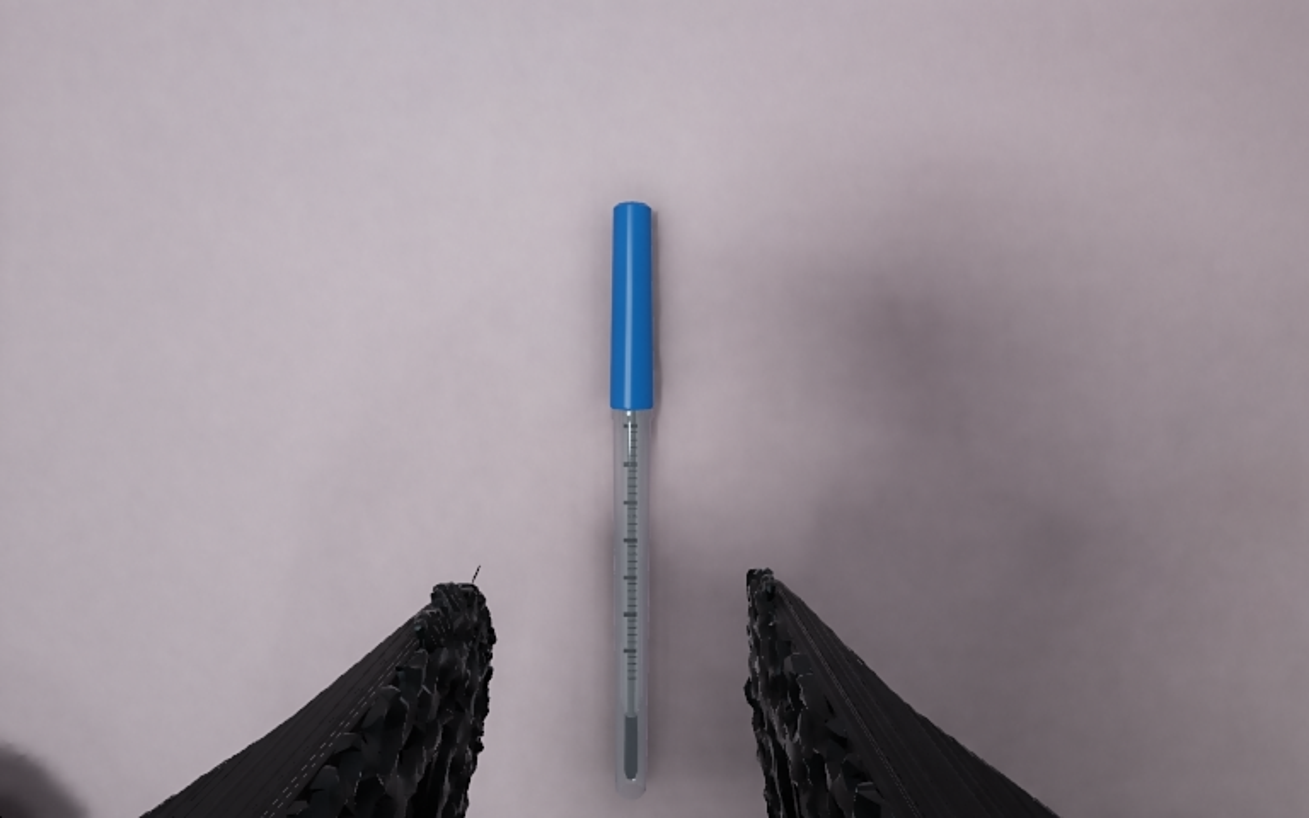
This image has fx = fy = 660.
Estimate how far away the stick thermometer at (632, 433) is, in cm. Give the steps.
Actual span ≈ 12.5 cm
Edge pixels: (632, 201), (632, 799)
Span in pixels = 799 - 201 = 598 px
Distance from the camera = focal length * actual span / span in pixels = 660 * 12.5 / 598 = 13.8 cm
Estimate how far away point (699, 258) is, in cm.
13.7
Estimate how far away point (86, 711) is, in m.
0.148
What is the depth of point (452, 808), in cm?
8.0
